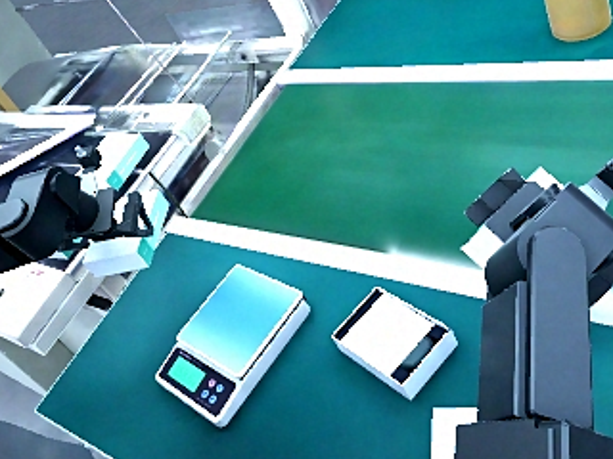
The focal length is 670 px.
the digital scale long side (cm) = 20.8
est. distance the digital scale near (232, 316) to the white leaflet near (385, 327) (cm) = 22.7
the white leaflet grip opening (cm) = 8.4
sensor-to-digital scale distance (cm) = 95.9
